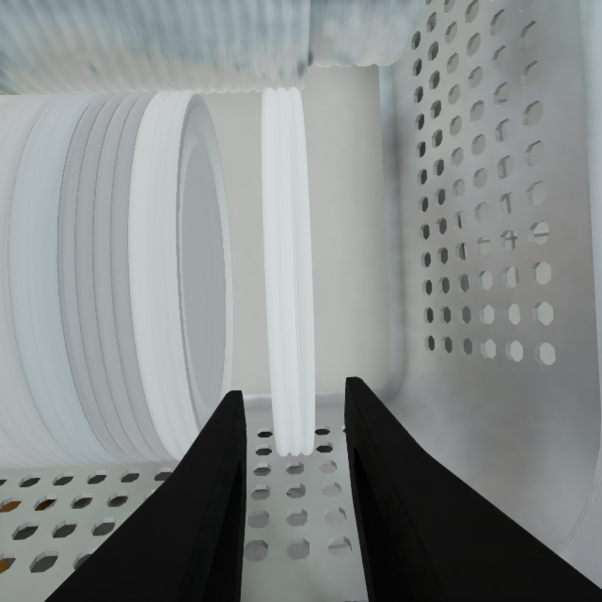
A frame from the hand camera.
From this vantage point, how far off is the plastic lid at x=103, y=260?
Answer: 0.116m
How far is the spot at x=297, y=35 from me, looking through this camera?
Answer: 0.156m
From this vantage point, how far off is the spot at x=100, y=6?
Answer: 0.145m
